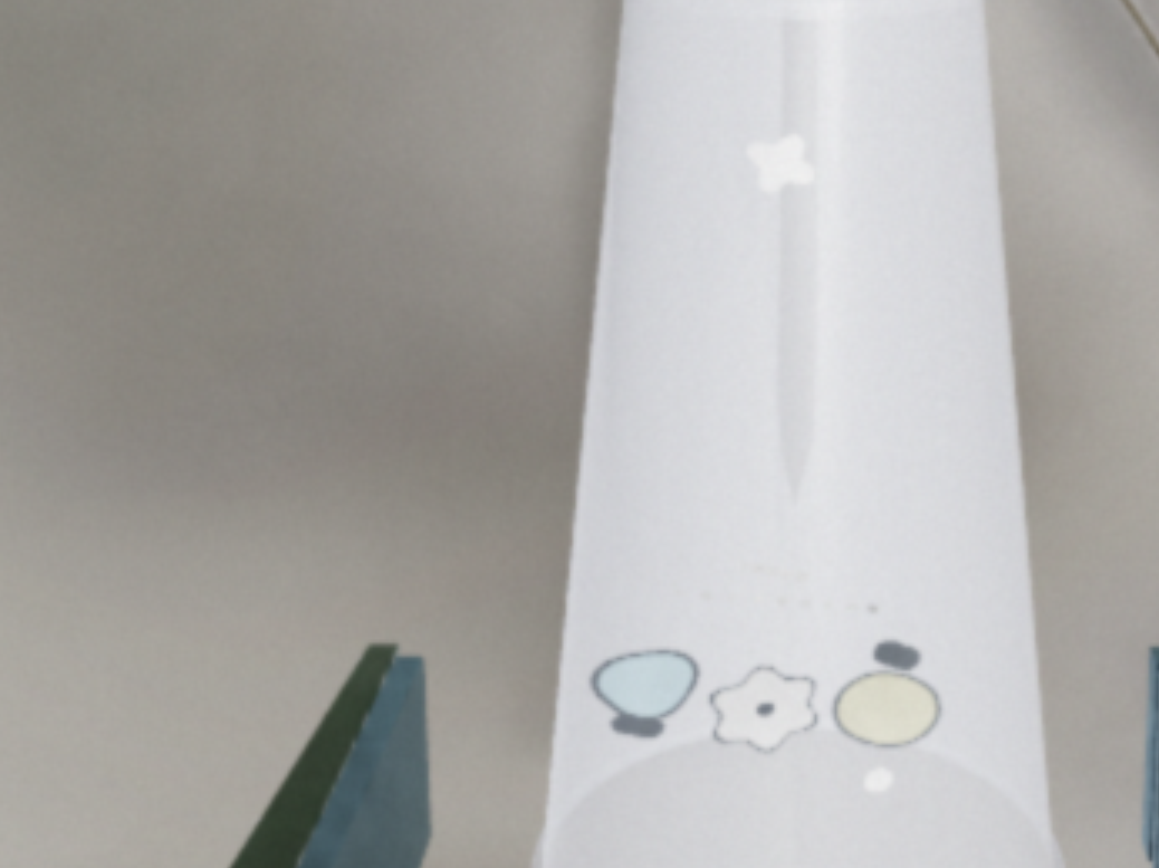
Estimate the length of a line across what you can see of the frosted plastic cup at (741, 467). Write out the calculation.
Real size ≈ 6.3 cm
Opposite edges: (580, 467), (1021, 467)
Size in the image = 1021 - 580 = 441 px
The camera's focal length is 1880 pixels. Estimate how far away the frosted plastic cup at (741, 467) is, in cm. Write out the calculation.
Distance from the camera = focal length · real size / size in the image = 1880 · 6.3 / 441 = 26.9 cm
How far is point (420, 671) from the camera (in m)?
0.21
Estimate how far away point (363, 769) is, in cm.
18.5
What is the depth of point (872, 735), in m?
0.25
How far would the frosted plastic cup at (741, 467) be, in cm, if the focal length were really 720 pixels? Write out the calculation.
Distance from the camera = focal length · real size / size in the image = 720 · 6.3 / 441 = 10.3 cm
